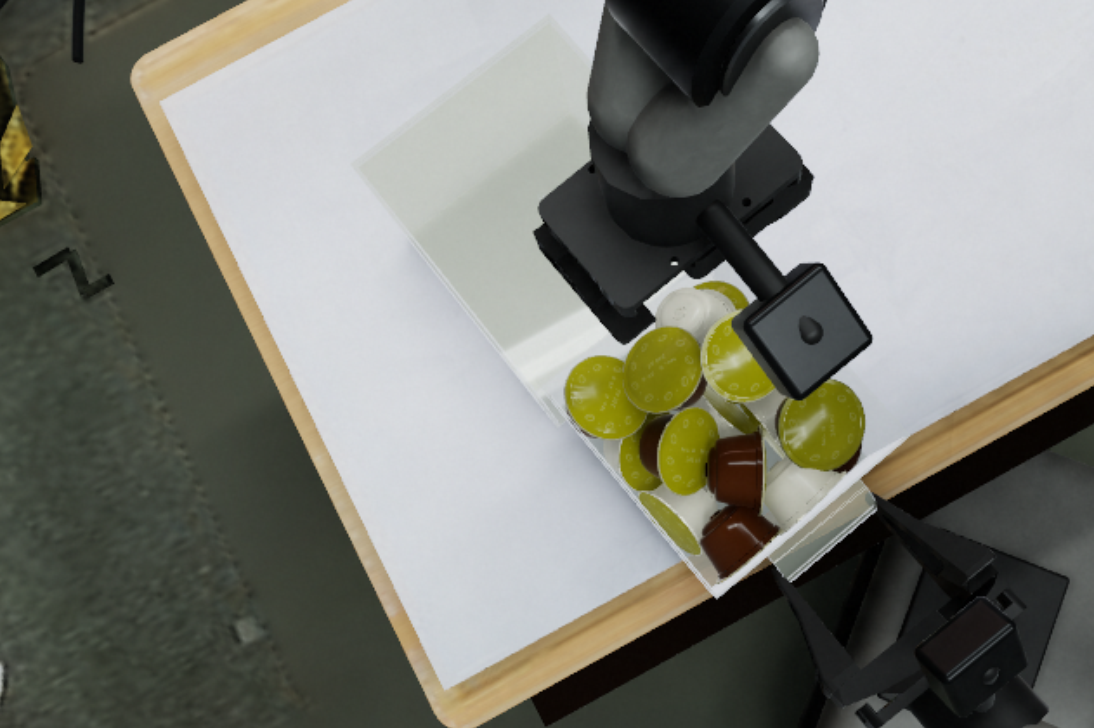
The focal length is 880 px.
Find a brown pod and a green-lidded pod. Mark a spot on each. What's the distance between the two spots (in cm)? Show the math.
Brown pod: at (748, 455), depth: about 52.6 cm
Green-lidded pod: at (829, 423), depth: about 52.1 cm
Gap in the image plane: about 5.1 cm
Depth gap = 52.6 - 52.1 = 0.5 cm
Straight-line distance = sqrt(gap in the image plane^2 + depth gap^2) = sqrt(5.1^2 + 0.5^2) = 5.1 cm
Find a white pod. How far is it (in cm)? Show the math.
Pixel: (791, 482)
Edge pixels: (773, 464), (814, 505)
Size in the image = sqrt((814 - 773)^2 + (505 - 464)^2) = 58 px
Real size: about 3.6 cm
Depth = focal length * real size / size in the image = 880 * 3.6 / 58 = 54.6 cm
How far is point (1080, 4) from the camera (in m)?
0.64
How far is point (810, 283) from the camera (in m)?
0.35
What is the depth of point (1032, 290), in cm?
61.1
